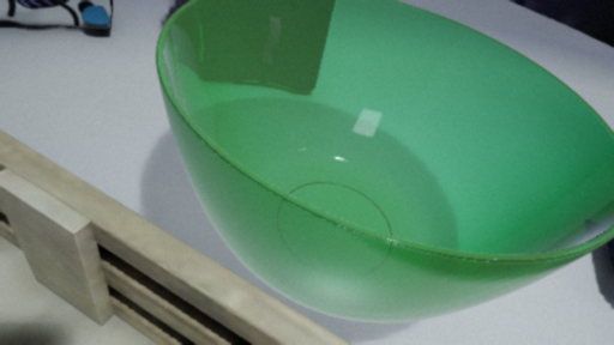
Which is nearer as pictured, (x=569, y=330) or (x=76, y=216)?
(x=76, y=216)

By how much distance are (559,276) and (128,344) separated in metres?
0.194

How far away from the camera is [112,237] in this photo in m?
0.099

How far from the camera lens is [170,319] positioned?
0.110 m

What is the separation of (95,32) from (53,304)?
0.677 feet

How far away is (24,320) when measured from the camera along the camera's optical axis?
0.125m

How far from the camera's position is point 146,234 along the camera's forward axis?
10.0 cm

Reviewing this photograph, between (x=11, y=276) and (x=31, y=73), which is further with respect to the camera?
(x=31, y=73)

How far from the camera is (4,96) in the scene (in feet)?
0.670

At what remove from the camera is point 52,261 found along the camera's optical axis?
0.115 m

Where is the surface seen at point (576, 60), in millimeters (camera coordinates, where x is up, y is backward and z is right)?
(127, -443, 304)

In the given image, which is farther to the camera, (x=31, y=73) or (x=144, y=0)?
(x=144, y=0)

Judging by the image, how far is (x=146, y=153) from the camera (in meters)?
0.195

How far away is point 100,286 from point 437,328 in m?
0.124

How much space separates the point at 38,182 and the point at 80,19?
8.06 inches

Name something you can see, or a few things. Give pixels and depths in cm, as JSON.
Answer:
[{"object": "green bowl", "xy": [385, 200], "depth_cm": 20.2}]

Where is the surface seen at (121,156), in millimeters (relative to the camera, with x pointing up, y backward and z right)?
(8, -191, -90)

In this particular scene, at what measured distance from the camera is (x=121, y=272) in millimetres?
112
